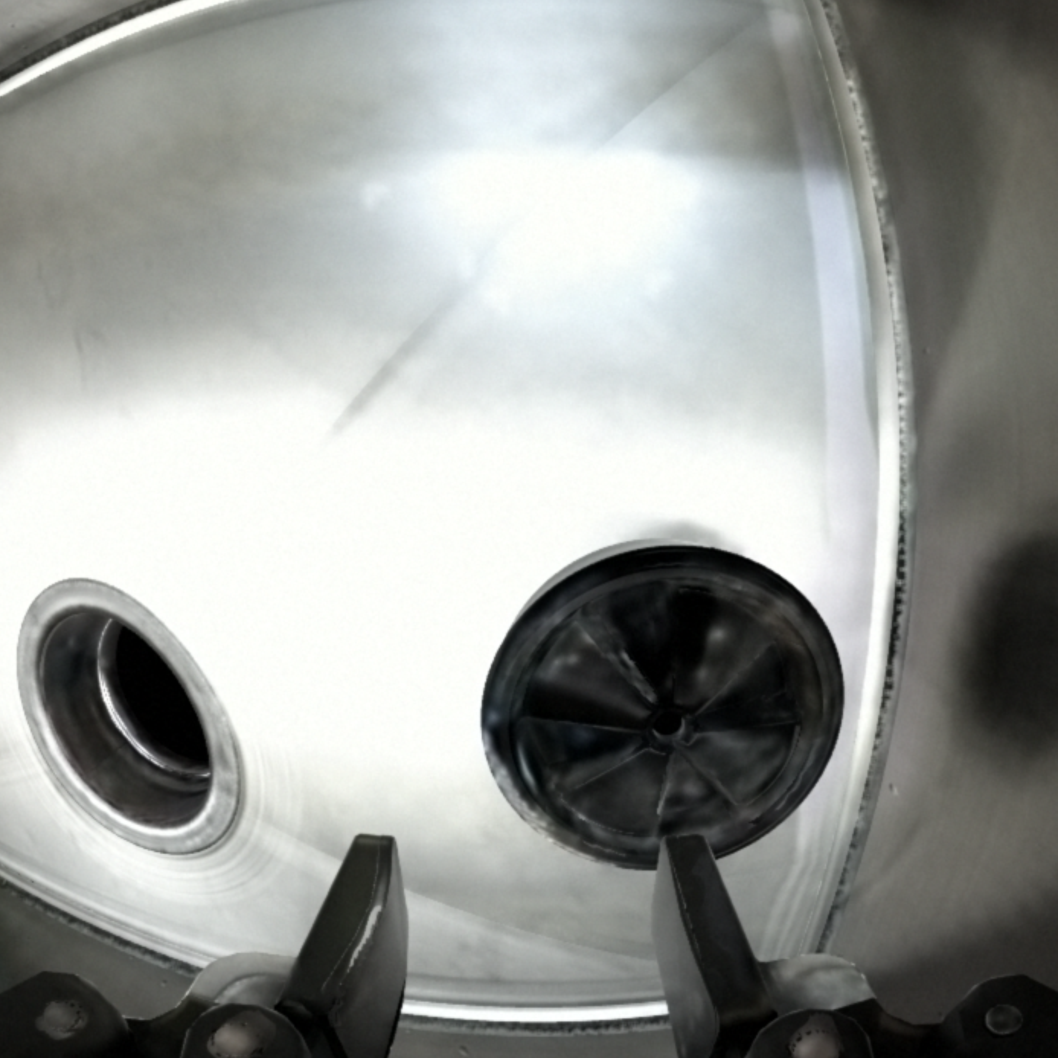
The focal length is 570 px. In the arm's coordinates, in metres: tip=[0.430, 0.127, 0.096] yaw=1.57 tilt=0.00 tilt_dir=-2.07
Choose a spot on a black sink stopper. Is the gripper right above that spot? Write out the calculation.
Black sink stopper: pixel (648, 618)
Spot straight below the gripper: (532, 715)
Gap right in the image ≈ 0.028 m
Gap up in the image ≈ 0.026 m
Image right, in the arm's axes = (cos(yaw), sin(yaw)) = (cos(1.57), sin(1.57)) = (0.001, 1.000)
Image up, in the arm's axes = (-sin(yaw), cos(yaw)) = (-1.000, 0.001)
Move = gap right × image right + gap up × image up = 0.028 × (0.001, 1.000) + 0.026 × (-1.000, 0.001) = (-0.026, 0.028) m
Target = tip + move = (0.430, 0.127) + (-0.026, 0.028) = (0.404, 0.155) m
Distance to move = √((-0.026)² + 0.028²) = 0.038 m
Lined up (within 0.02 m)? 0.038 ≥ 0.02, so no
